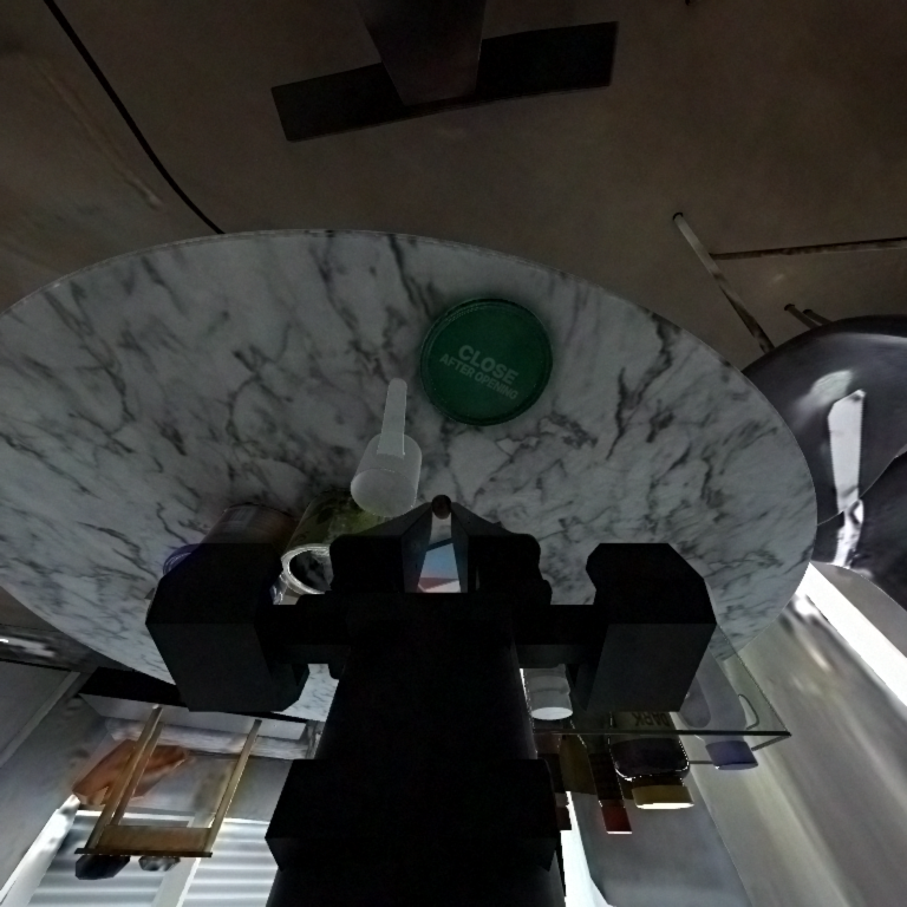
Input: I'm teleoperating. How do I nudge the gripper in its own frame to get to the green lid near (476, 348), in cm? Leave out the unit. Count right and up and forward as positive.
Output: (2.2, 9.3, 3.9)
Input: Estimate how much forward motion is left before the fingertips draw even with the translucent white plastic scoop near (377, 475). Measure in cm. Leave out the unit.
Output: 6.3
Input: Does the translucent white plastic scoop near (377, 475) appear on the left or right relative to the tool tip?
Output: left
